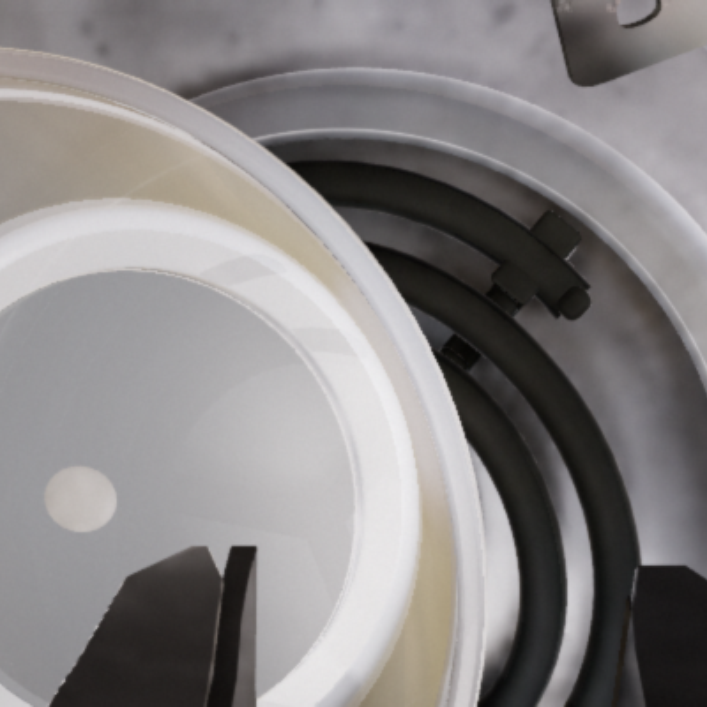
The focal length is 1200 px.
How far is pixel column 562, row 66 laterally from where the fingertips are?
right 0.9 in
In which direction and by how much should the end effector translate sideways to align with pixel column 536, row 668?
right 0.6 in
